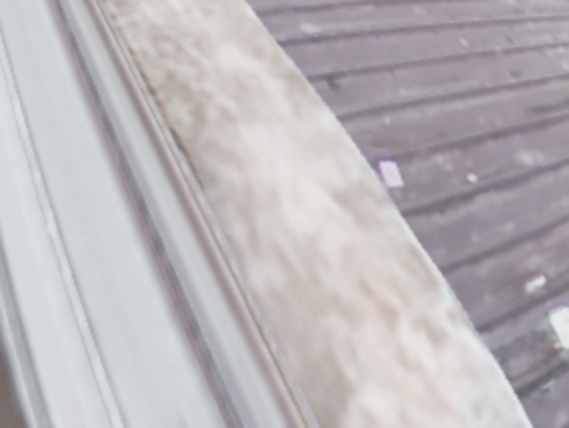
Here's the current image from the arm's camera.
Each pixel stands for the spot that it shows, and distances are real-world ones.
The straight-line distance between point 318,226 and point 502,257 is 71.7 inches.
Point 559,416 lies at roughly 62.6 inches from the camera.
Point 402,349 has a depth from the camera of 7.7 inches.
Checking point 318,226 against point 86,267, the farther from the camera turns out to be point 318,226.
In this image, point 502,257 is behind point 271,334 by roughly 67.4 inches.
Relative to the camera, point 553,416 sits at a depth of 62.4 inches.
